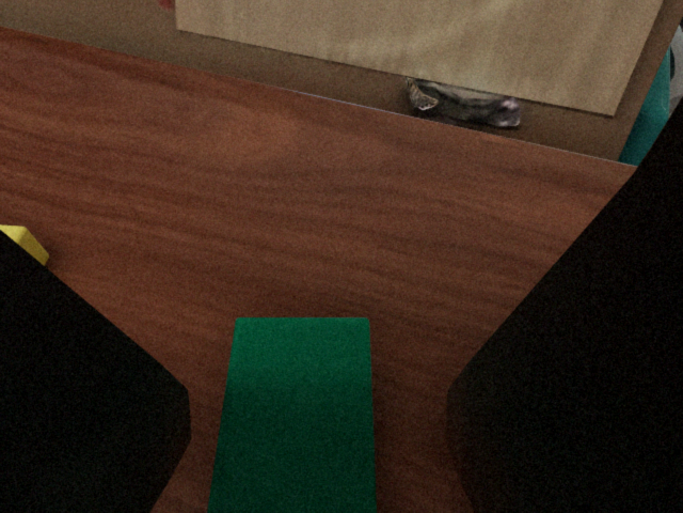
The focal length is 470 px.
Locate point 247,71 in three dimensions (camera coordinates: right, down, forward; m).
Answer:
(-0.049, -0.096, 0.247)

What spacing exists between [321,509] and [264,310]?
6.6cm

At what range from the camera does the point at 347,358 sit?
0.096 meters

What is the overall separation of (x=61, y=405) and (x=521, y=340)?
0.057 meters

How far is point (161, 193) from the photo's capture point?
0.537ft

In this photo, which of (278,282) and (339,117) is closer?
(278,282)

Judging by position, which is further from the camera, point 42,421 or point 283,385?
point 283,385

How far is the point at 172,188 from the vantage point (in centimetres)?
16.5

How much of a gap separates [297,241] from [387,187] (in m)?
0.038

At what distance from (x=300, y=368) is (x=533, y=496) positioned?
1.93 inches

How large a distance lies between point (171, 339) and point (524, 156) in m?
0.136

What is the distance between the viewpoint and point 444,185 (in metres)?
0.166

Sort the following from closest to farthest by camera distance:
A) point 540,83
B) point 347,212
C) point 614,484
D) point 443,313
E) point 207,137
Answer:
point 614,484 < point 443,313 < point 347,212 < point 207,137 < point 540,83

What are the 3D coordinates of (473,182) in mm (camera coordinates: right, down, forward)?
(46, -26, 167)

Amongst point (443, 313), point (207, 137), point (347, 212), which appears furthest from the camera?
point (207, 137)

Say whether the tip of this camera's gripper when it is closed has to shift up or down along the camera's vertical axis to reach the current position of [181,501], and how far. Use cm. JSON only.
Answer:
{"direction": "down", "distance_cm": 2.3}

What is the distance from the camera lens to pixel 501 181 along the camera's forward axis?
0.548 ft

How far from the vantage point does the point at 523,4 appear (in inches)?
7.60

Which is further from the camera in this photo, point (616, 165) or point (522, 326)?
point (616, 165)

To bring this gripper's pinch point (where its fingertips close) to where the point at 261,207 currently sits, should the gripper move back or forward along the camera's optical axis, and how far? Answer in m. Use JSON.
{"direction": "forward", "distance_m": 0.060}

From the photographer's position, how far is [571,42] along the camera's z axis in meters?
0.193

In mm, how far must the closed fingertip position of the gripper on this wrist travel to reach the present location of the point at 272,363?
15

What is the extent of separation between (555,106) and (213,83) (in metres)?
0.148

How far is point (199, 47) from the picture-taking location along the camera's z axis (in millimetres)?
250

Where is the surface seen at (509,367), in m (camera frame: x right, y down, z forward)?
(0.023, 0.015, 0.065)

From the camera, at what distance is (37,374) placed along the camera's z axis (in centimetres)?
5.3

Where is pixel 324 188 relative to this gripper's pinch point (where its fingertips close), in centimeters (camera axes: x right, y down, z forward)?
(-0.1, -5.6, 6.5)
